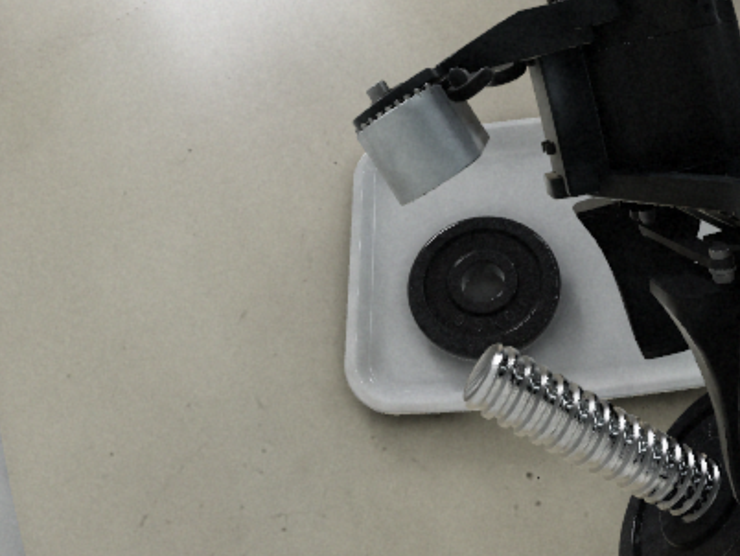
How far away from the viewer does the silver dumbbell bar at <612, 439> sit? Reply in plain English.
I'd estimate 203 mm.
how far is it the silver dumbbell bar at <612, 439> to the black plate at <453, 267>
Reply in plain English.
Somewhere around 205 mm.
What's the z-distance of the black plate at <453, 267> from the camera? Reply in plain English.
The camera is 398 mm from the black plate at <453, 267>.
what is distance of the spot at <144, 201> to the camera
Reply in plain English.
Close to 512 mm.
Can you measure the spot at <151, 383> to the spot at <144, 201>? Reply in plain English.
They're about 157 mm apart.
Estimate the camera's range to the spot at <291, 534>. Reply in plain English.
About 368 mm.
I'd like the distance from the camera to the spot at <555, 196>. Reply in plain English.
190 mm, roughly.
